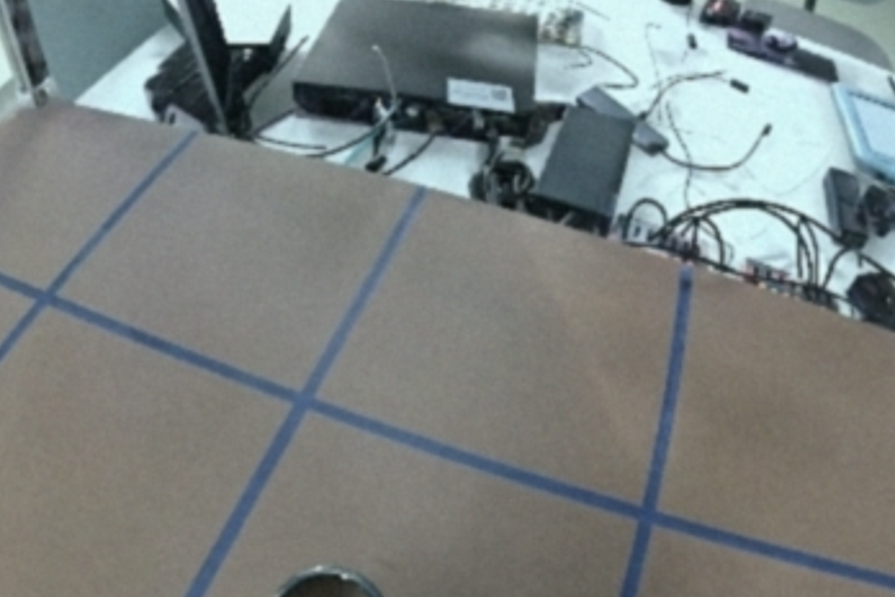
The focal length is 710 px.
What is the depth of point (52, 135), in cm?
68.6
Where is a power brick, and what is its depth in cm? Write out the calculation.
Pixel: (592, 142)
Endpoints: (545, 158), (622, 180)
Size in pixels = √((622 − 545)² + (180 − 158)²) = 80 px
True size ≈ 8.5 cm
Distance = focal length × true size / size in pixels = 710 × 8.5 / 80 = 75.4 cm
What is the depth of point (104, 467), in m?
0.44
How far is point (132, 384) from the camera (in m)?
0.48
